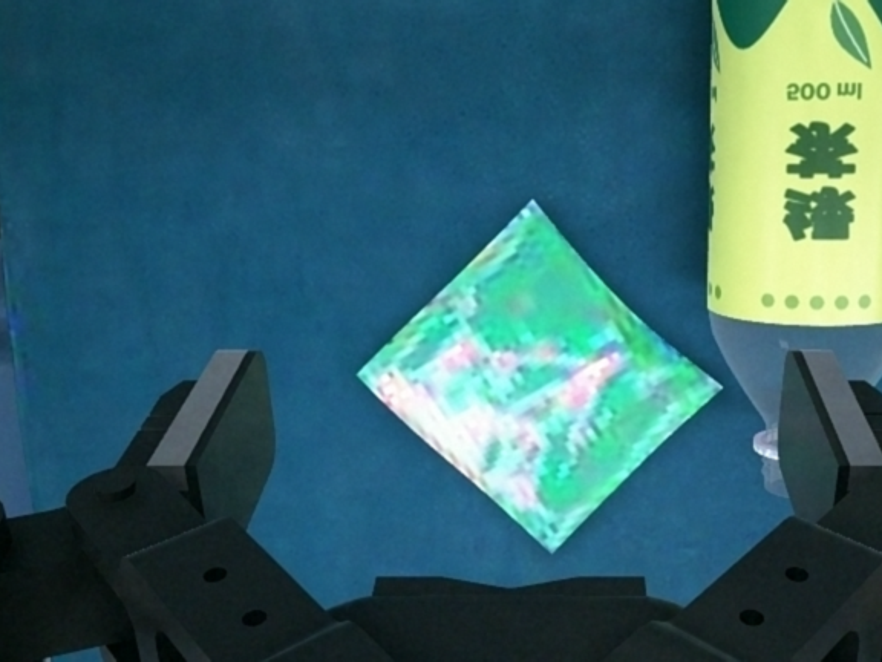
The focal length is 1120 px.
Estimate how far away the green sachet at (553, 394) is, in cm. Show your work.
Physical span ~ 9.8 cm
Opposite edges: (445, 286), (630, 471)
Span in the image = sqrt((630 - 445)**2 + (471 - 286)**2) = 262 px
Depth = focal length * physical span / span in the image = 1120 * 9.8 / 262 = 41.9 cm
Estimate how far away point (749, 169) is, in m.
0.344
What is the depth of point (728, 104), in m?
0.349
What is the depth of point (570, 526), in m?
0.421
